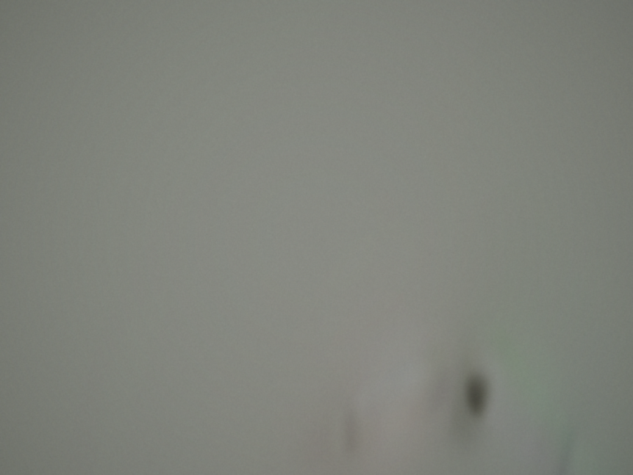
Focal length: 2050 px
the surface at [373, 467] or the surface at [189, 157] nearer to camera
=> the surface at [189, 157]
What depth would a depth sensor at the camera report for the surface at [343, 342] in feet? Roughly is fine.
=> 15 feet
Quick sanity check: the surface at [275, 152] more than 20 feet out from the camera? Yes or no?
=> no
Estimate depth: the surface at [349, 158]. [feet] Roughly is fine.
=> 14 feet
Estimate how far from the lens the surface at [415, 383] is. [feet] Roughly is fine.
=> 15 feet
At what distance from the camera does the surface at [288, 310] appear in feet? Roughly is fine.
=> 14 feet
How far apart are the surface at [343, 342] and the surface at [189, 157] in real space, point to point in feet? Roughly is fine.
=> 2 feet
